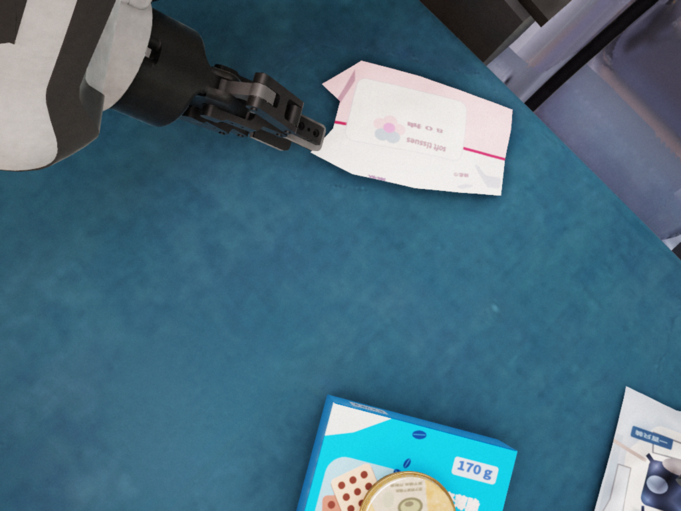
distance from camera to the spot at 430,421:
0.733 m.
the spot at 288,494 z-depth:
0.716 m.
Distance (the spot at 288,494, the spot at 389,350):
0.155 m.
